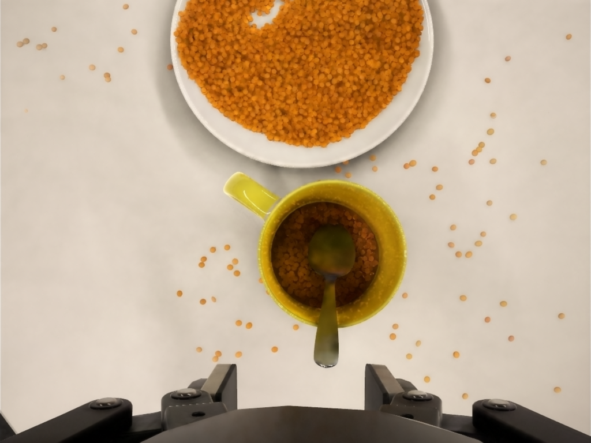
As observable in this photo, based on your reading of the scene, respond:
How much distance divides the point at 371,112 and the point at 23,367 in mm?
312

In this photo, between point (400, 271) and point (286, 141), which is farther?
point (286, 141)

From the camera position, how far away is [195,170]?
0.39 m

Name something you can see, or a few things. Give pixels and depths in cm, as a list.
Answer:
- mug (389, 245): 32.5 cm
- plate (396, 108): 38.0 cm
- spoon (323, 252): 36.0 cm

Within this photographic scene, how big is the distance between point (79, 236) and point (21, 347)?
8.9 centimetres

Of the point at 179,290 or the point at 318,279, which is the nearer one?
the point at 318,279

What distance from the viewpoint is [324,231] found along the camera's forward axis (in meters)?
0.37

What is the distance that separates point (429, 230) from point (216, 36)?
0.21m

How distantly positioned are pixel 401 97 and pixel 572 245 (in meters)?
0.17

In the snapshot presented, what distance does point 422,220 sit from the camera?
390mm

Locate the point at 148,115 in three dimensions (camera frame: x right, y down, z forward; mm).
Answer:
(-110, -80, 395)

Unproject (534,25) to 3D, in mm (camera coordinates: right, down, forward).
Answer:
(182, -150, 402)

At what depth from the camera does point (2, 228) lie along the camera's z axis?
388 mm

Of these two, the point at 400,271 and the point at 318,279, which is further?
the point at 318,279

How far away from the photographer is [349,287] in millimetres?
358

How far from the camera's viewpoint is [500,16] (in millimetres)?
402

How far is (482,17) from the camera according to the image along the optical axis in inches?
15.83

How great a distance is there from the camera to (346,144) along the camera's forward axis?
37.9 centimetres
